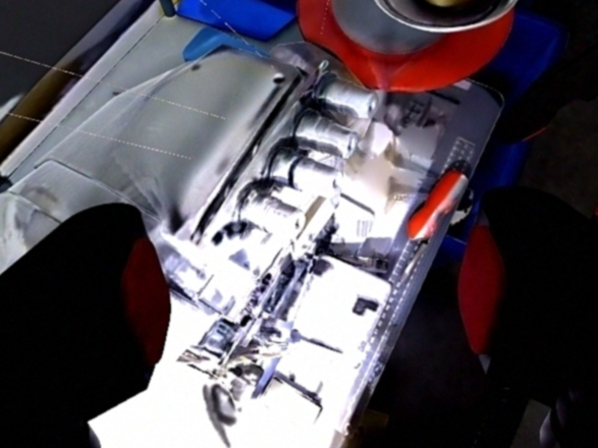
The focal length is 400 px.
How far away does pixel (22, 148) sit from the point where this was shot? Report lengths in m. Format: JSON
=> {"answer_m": 0.524}
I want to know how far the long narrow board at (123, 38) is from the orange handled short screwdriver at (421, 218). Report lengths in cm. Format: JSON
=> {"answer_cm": 49.3}
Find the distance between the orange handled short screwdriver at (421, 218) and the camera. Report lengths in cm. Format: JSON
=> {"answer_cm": 45.9}
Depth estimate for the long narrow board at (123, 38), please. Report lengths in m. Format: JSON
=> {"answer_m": 0.585}
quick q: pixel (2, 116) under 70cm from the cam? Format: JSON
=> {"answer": true}
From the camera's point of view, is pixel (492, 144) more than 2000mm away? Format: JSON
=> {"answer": false}
